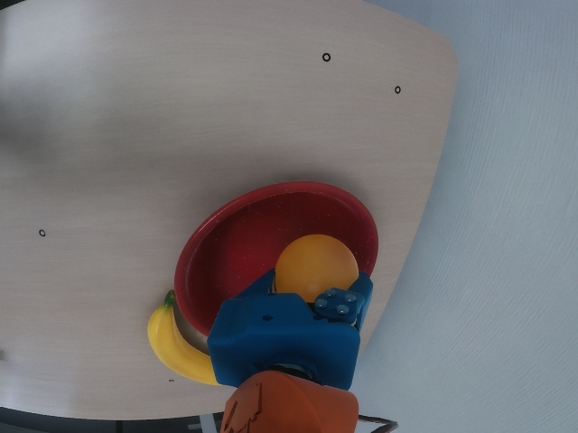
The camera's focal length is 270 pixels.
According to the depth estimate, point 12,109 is 11 centimetres from the camera.
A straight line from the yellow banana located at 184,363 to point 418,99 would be 36 centimetres long.
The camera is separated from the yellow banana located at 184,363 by 24 centimetres.
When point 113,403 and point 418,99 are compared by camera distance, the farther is point 113,403.
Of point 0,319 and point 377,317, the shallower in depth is point 0,319.
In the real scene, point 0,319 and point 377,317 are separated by 53 centimetres, point to point.
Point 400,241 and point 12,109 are 40 centimetres apart.
